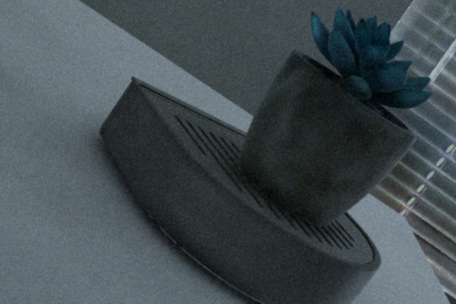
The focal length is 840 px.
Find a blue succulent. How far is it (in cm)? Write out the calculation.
Location: (332, 150)
Edge pixels: (286, 210), (390, 30)
Apparent span = √((390 − 286)² + (210 − 30)²) = 208 px
True span ≈ 8.0 cm
Depth = focal length × true span / apparent span = 840 × 8.0 / 208 = 32.3 cm
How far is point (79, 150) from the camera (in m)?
0.334
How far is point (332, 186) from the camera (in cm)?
32.2
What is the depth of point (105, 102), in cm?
41.8
